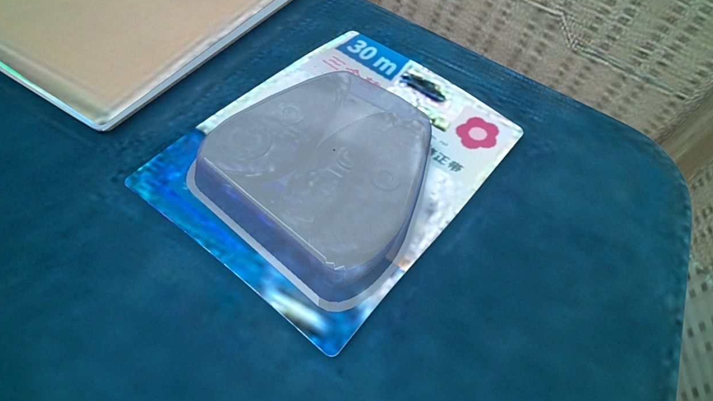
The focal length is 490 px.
Of the pair point column 220, row 19 and point column 266, row 310, the one farther out is point column 220, row 19.
Point column 266, row 310 and point column 509, row 59 sit about 576 mm from each other.
Seen from the camera, point column 606, row 6 lies at a depth of 559 mm.
Between point column 509, row 59 and point column 202, row 342, the one that lies farther from the camera is point column 509, row 59.
As far as I can tell, point column 165, row 356 is 182 mm from the camera.
The straight-line distance between point column 220, row 19 and point column 202, row 342 is 187 mm.
Measured from the camera, point column 357, row 400 is 184 mm away.
